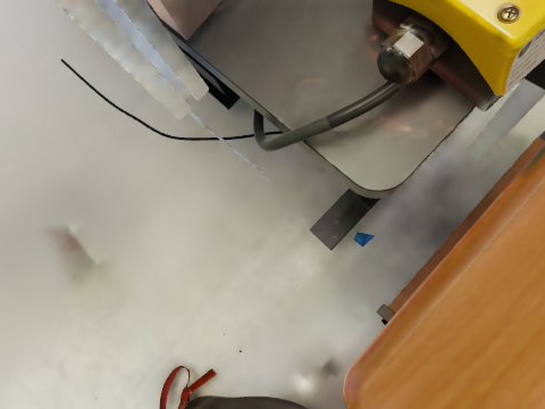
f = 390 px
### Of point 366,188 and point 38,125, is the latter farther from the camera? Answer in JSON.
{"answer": true}

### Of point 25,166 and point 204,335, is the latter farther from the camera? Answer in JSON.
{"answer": false}

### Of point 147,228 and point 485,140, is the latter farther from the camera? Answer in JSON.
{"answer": false}

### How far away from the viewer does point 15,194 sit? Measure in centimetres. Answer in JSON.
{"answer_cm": 113.6}

